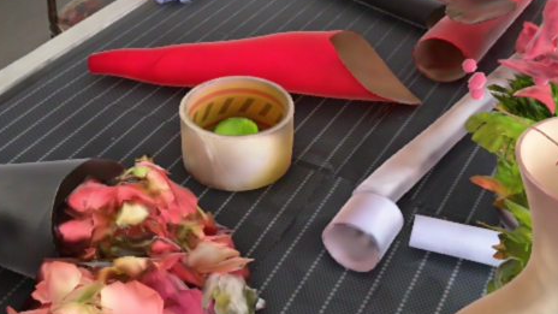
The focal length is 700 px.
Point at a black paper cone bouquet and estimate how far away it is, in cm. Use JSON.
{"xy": [160, 306], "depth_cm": 33.6}
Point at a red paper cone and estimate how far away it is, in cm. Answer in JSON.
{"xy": [290, 55], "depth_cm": 58.8}
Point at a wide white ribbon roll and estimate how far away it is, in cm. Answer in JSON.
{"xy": [349, 230], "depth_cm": 47.1}
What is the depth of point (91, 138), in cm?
58.8
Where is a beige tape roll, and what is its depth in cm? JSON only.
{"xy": [256, 98], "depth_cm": 56.4}
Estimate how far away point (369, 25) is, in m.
0.74
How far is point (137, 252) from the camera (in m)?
0.39
